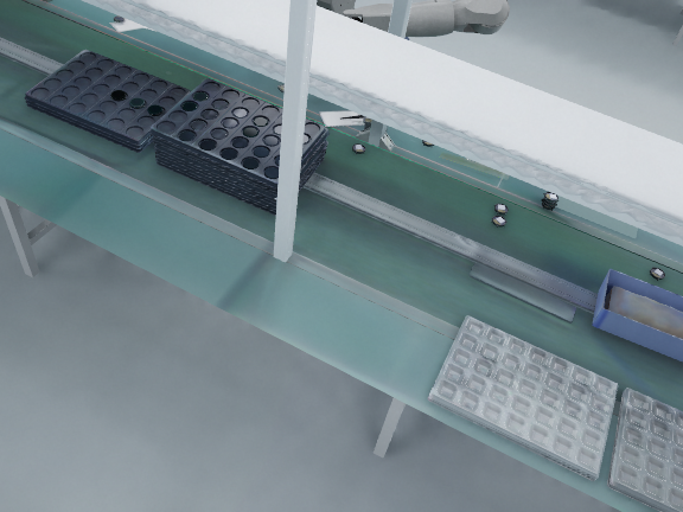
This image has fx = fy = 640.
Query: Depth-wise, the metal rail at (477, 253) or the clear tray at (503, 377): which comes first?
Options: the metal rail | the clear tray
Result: the clear tray
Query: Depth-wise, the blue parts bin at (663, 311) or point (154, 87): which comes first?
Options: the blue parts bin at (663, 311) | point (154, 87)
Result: the blue parts bin at (663, 311)
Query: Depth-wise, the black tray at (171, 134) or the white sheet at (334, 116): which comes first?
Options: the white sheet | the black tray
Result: the black tray
